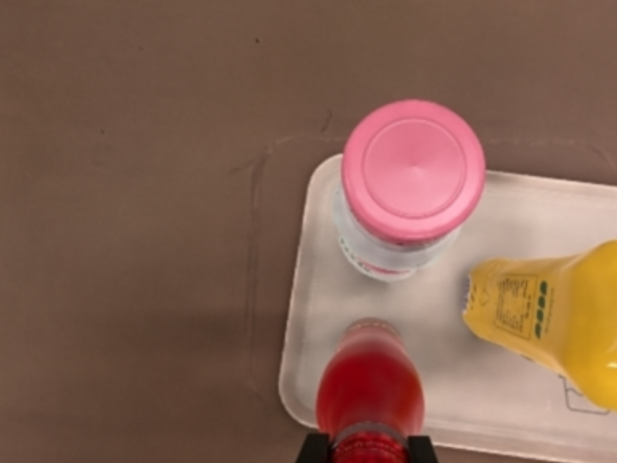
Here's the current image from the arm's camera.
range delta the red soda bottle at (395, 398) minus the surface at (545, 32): -6.2 inches
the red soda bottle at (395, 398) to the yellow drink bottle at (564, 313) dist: 2.9 inches
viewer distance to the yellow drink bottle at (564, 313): 4.5 inches
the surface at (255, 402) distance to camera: 11.3 inches
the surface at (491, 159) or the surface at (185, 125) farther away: the surface at (185, 125)
